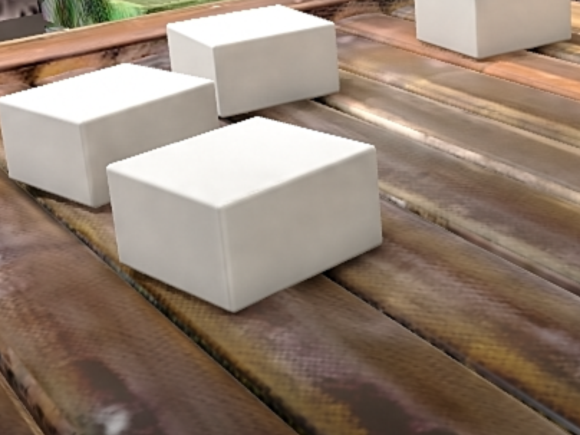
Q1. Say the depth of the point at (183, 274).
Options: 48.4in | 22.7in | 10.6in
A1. 10.6in

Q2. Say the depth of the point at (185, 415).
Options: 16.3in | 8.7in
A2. 8.7in

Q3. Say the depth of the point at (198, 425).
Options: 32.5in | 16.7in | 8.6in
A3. 8.6in

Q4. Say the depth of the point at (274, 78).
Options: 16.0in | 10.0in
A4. 16.0in

